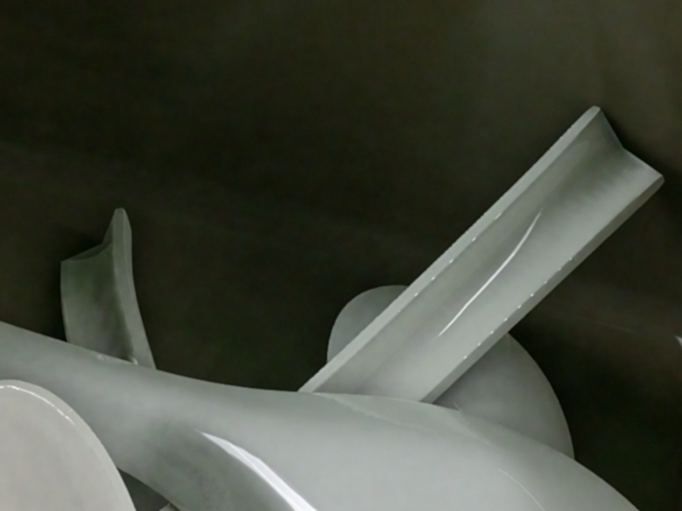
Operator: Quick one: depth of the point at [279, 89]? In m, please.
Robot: 0.480 metres
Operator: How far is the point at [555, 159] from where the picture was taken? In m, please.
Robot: 0.457 metres
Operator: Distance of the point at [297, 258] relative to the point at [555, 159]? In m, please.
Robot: 0.056 metres
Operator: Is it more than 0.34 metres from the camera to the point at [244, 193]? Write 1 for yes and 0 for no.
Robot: 1
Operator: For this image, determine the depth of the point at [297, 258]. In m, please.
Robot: 0.498 metres
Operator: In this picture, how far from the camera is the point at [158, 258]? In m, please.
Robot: 0.499 metres
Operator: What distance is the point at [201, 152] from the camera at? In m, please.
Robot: 0.496 metres
